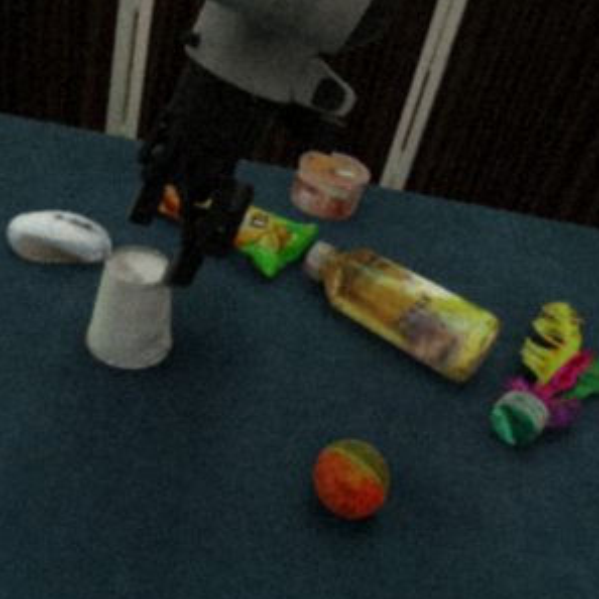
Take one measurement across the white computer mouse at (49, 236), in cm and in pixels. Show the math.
True span ≈ 9.7 cm
Edges: (8, 236), (108, 236)
Span in the image = 108 − 8 = 100 px
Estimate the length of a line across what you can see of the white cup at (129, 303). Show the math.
True span ≈ 10.3 cm
Edges: (129, 246), (129, 369)
Span in the image = 369 − 246 = 123 px
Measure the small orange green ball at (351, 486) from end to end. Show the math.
True span ≈ 5.2 cm
Edges: (351, 439), (351, 518)
Span in the image = 518 − 439 = 79 px
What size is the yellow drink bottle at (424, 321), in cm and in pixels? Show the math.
True span ≈ 17.5 cm
Edges: (320, 267), (487, 354)
Span in the image = √((487 − 320)² + (354 − 267)²) = 188 px
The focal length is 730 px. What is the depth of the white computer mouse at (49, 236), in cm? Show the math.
Distance from the camera = focal length × true span ÷ span in the image = 730 × 9.7 ÷ 100 = 70.8 cm
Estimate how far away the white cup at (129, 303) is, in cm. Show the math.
Distance from the camera = focal length × true span ÷ span in the image = 730 × 10.3 ÷ 123 = 61.1 cm
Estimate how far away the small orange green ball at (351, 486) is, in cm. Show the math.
Distance from the camera = focal length × true span ÷ span in the image = 730 × 5.2 ÷ 79 = 48.1 cm
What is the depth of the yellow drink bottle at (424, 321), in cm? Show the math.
Distance from the camera = focal length × true span ÷ span in the image = 730 × 17.5 ÷ 188 = 68.0 cm
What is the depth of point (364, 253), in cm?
71.5
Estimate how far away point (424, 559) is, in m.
0.502
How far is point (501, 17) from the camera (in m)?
1.258
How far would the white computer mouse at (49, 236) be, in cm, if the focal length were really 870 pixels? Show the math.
Distance from the camera = focal length × true span ÷ span in the image = 870 × 9.7 ÷ 100 = 84.4 cm
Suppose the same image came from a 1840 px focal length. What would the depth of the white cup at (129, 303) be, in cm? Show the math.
Distance from the camera = focal length × true span ÷ span in the image = 1840 × 10.3 ÷ 123 = 154.1 cm
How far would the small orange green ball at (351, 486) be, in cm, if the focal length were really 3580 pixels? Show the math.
Distance from the camera = focal length × true span ÷ span in the image = 3580 × 5.2 ÷ 79 = 235.6 cm
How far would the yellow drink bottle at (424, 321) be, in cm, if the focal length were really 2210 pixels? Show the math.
Distance from the camera = focal length × true span ÷ span in the image = 2210 × 17.5 ÷ 188 = 205.7 cm
